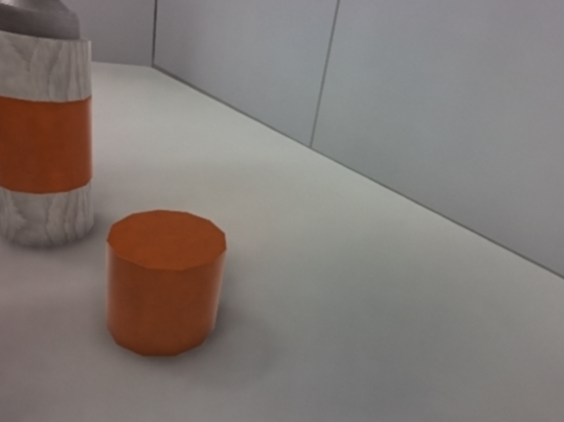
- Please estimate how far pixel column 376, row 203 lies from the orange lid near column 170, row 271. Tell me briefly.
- Somewhere around 0.232 metres.
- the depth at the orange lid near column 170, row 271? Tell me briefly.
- Estimated at 0.134 metres.
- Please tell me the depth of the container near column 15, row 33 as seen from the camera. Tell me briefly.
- Estimated at 0.158 metres.
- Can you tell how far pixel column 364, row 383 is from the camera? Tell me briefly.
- Roughly 0.159 metres from the viewpoint.
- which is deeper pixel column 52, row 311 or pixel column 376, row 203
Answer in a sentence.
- I'd go with pixel column 376, row 203.
